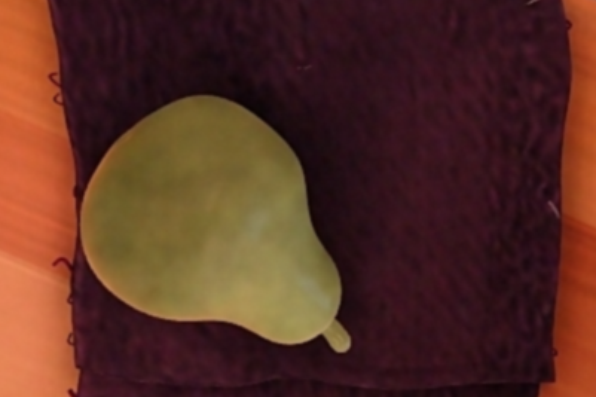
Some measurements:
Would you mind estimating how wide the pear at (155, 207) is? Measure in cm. 4.0cm
